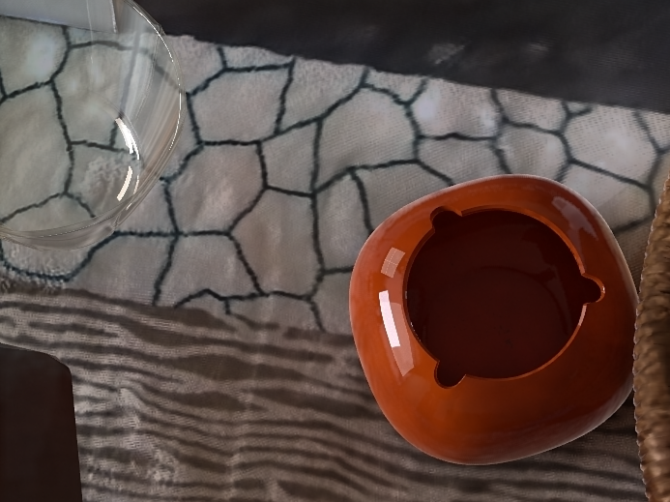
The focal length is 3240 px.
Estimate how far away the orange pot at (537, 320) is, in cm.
102.3
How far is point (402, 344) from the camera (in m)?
1.015
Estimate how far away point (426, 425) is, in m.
1.017
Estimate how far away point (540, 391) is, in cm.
101.1
